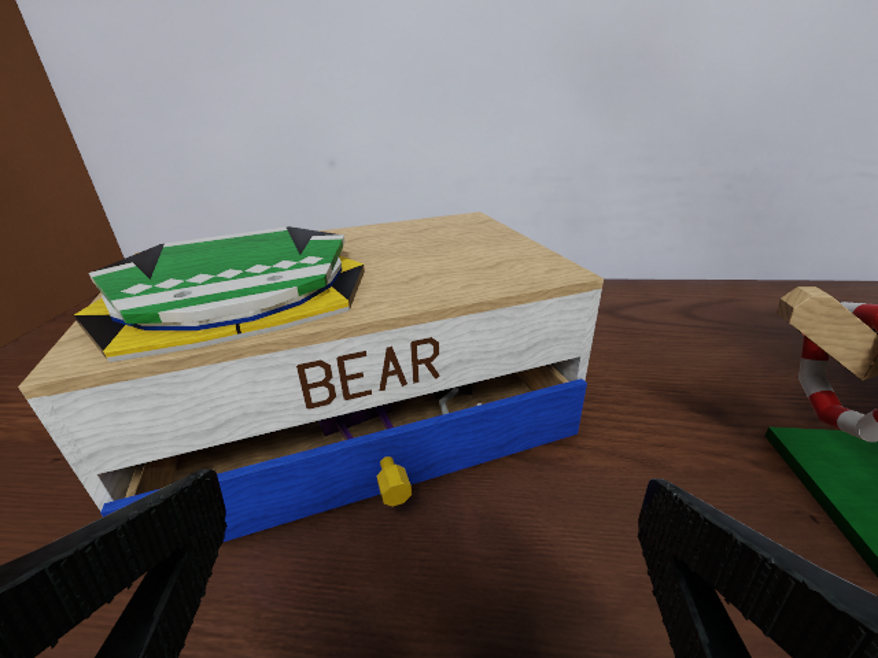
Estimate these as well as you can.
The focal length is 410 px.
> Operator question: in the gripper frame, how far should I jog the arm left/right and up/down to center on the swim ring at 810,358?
The alignment correction needed for the swim ring at 810,358 in the end effector's frame is 23.2 centimeters to the right and 4.9 centimeters down.
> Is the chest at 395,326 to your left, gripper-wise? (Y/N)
Y.
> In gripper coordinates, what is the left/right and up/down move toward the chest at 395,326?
Aligning the claw with the chest at 395,326 in the end effector's frame takes 2.5 centimeters to the left and 2.2 centimeters down.
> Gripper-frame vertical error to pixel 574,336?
The TCP, moving up or down in the tool frame to center on pixel 574,336, needs to go 4.8 centimeters down.
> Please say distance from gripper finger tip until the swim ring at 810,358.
That's about 28.9 centimeters.
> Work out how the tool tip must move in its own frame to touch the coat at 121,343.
In gripper coordinates, the offset from the fingertips to the coat at 121,343 is 15.7 centimeters to the left, 1.6 centimeters down and 11.2 centimeters forward.
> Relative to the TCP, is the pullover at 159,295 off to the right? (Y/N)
N.
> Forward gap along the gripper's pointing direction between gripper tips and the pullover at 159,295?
About 14.0 centimeters.
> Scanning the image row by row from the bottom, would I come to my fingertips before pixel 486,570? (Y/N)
N.
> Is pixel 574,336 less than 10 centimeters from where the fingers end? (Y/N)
N.
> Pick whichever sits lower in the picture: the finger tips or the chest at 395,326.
In the picture, the finger tips appear lower than the chest at 395,326.
